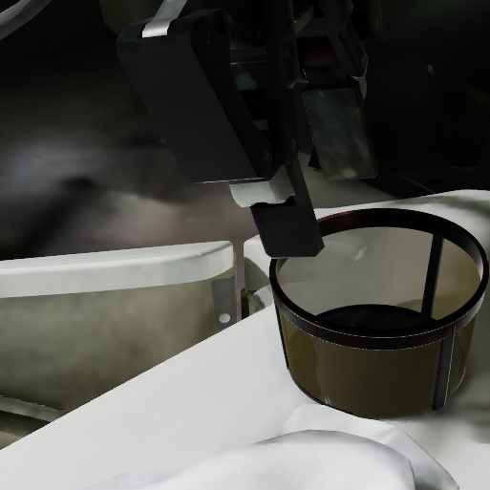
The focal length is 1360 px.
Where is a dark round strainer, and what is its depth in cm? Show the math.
Pixel: (378, 275)
Opposite edges: (276, 313), (476, 313)
Span in the image = 476 - 276 = 200 px
Real span ≈ 8.0 cm
Distance from the camera = focal length · real span / span in the image = 1360 · 8.0 / 200 = 54.4 cm
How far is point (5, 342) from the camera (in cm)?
70.5
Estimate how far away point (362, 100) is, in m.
0.498
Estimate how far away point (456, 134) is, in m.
2.412
